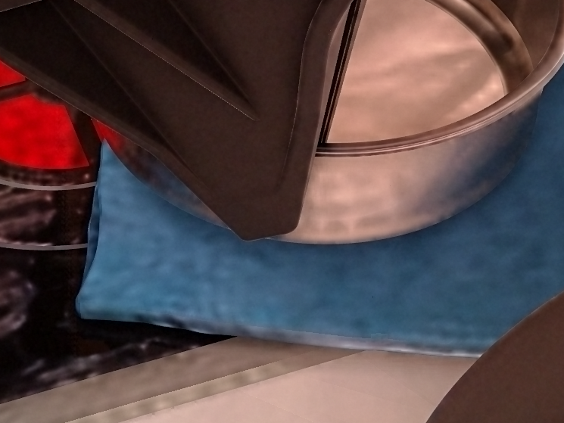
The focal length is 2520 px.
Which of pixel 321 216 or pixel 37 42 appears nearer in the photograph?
pixel 37 42

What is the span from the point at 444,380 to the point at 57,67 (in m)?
0.100

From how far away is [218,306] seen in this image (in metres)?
0.466

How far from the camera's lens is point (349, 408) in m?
0.465

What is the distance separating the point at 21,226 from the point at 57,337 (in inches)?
1.11

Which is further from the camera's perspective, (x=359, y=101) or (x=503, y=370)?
(x=359, y=101)

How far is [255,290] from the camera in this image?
0.468 metres

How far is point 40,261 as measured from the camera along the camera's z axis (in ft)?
1.578

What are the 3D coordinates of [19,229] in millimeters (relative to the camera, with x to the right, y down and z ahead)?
(-51, 4, 486)

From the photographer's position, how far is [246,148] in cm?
43.6

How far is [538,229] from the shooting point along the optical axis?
48.4 cm

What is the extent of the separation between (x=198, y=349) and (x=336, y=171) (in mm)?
45

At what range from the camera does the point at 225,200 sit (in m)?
0.449

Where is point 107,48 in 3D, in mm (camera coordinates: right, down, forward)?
(-30, -28, 427)

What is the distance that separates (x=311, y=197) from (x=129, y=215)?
42 mm

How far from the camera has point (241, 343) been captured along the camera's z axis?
469 mm

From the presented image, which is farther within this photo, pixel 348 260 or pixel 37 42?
pixel 348 260

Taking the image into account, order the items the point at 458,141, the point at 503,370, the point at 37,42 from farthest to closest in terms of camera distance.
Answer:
the point at 458,141, the point at 37,42, the point at 503,370

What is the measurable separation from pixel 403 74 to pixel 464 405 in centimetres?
22.7

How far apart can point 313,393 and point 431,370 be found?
0.023m

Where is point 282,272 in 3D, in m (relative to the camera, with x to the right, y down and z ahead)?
(0.000, 0.011, 0.470)

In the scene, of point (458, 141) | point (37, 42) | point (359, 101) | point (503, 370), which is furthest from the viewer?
point (359, 101)

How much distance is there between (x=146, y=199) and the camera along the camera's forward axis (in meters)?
0.481
